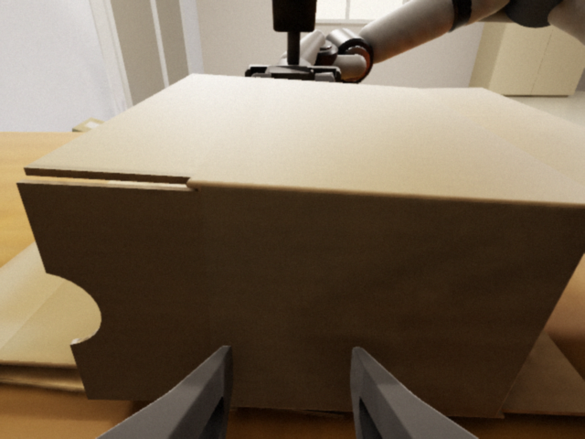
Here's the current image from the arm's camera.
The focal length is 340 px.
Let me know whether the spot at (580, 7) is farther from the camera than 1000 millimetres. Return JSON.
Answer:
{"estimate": false}
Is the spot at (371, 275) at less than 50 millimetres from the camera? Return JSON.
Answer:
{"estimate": false}
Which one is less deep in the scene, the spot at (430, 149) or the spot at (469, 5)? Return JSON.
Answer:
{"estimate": "spot at (430, 149)"}
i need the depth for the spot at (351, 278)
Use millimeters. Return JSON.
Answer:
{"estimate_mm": 116}
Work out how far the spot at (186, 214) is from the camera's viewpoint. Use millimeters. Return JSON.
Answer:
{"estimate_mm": 105}
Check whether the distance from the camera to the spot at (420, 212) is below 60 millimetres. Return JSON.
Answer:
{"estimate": false}
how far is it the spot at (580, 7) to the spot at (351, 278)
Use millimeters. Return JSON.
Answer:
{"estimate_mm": 548}
